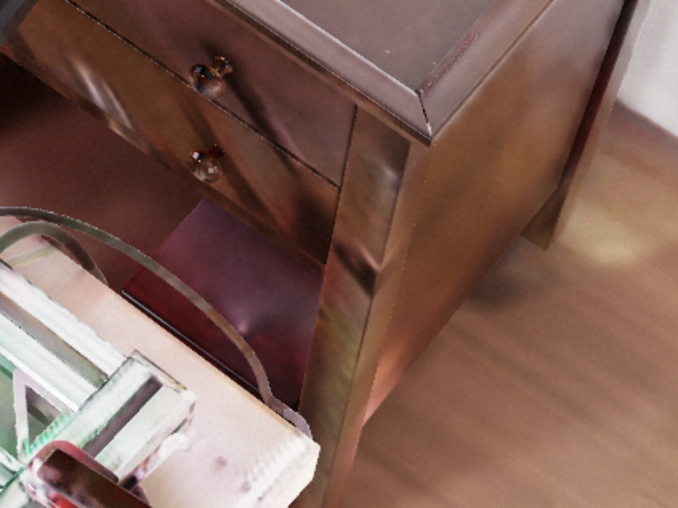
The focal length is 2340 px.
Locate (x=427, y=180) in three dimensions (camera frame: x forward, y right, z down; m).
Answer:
(1.494, 0.056, -0.047)

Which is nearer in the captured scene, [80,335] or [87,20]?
[80,335]

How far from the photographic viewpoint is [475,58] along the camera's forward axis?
1309mm

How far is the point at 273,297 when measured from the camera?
1.821 metres

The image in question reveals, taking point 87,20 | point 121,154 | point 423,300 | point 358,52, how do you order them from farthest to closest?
1. point 121,154
2. point 423,300
3. point 87,20
4. point 358,52

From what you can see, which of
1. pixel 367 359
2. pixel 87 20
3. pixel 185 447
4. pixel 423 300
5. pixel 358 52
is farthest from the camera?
pixel 423 300

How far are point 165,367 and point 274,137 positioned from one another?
311 millimetres

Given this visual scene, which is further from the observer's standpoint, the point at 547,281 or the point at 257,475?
the point at 547,281

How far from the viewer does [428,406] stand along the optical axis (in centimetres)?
195.5

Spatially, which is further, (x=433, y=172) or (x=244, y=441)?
(x=433, y=172)

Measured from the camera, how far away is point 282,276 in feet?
6.005

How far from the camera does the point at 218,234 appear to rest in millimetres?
1842

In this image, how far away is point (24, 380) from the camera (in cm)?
111.8

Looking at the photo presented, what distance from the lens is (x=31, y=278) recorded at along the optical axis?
118.4 cm

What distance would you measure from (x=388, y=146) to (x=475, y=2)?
9.8cm

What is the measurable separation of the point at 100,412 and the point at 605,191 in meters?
1.030

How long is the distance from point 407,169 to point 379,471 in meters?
0.590

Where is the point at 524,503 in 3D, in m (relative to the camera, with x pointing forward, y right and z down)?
(1.921, 0.153, 0.205)

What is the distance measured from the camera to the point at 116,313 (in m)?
1.180

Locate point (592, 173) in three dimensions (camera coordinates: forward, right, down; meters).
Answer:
(2.079, 0.225, -0.071)

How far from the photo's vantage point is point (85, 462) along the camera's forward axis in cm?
108.7

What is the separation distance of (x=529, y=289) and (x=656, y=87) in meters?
0.219

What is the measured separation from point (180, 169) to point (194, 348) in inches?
10.39
